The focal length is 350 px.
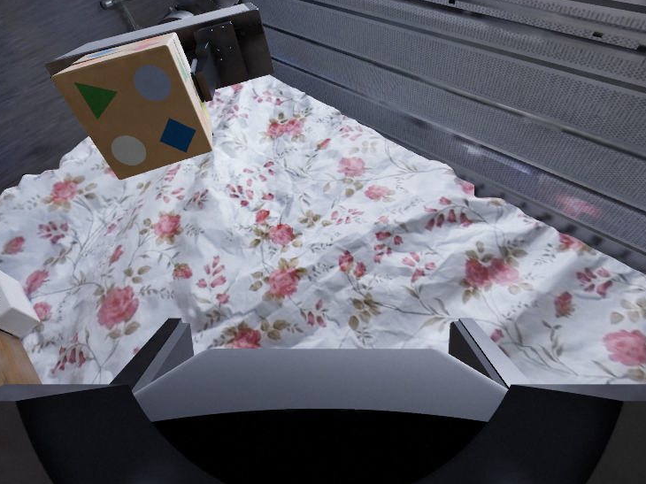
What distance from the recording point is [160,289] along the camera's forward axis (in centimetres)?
64.4

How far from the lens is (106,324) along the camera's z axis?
2.077 ft

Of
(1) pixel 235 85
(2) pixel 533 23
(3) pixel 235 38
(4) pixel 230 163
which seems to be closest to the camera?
(3) pixel 235 38

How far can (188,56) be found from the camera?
0.253 metres

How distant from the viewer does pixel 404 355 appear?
2.7 cm

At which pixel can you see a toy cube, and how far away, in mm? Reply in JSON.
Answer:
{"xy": [136, 104], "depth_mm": 158}

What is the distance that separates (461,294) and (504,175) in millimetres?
1144

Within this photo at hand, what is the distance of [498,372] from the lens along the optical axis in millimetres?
87

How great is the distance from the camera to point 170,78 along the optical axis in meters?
0.155

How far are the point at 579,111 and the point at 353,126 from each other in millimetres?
848

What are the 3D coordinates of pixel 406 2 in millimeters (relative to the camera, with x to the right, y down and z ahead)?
(317, -909, 1331)

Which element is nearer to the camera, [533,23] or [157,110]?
[157,110]

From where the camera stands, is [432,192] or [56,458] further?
[432,192]

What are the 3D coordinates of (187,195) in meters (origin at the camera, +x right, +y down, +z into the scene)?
(-0.294, -0.100, 0.762)

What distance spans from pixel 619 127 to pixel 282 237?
116.6 centimetres

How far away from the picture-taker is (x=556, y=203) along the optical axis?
1.476 metres

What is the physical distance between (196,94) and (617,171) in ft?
4.937

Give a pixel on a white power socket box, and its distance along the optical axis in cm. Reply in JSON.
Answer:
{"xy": [16, 316], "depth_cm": 65.5}

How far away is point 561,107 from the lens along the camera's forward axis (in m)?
1.207
